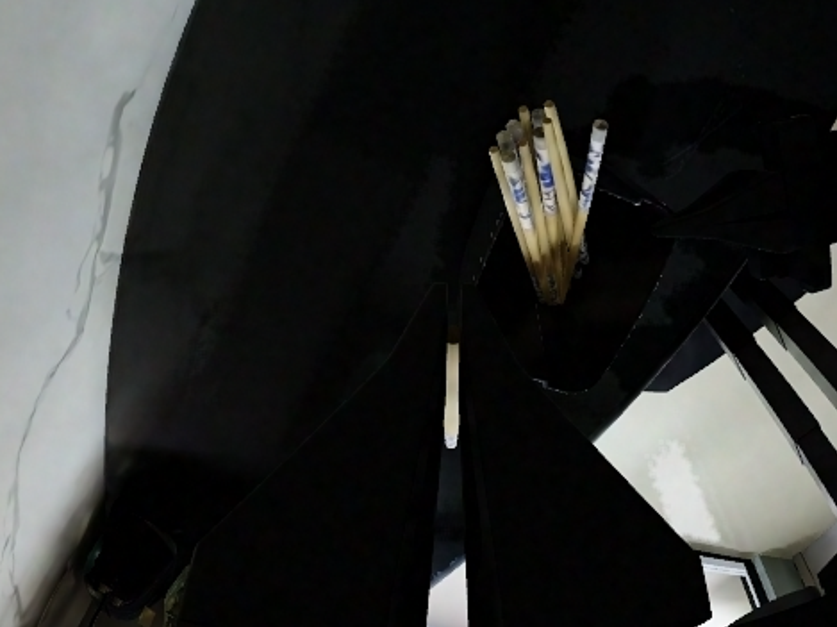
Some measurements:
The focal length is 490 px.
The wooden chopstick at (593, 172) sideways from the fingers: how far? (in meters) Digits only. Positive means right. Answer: 0.072
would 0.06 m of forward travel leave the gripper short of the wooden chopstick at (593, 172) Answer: Yep
